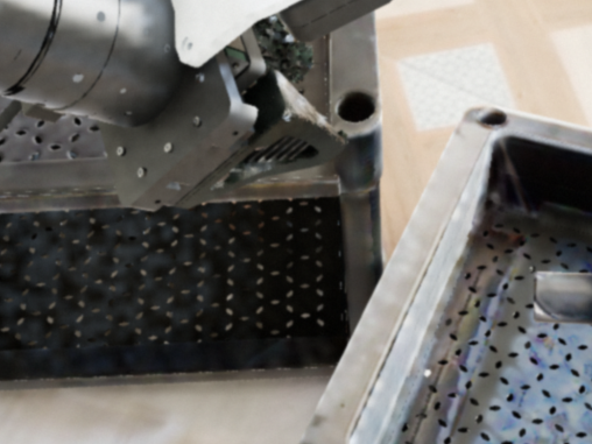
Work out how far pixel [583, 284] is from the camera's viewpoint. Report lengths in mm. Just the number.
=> 424
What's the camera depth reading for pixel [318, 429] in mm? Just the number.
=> 601
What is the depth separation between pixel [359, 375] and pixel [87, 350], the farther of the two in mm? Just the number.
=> 192
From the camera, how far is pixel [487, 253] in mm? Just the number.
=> 804
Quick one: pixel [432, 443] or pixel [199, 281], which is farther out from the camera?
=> pixel [199, 281]
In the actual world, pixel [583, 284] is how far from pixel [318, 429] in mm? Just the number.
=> 220
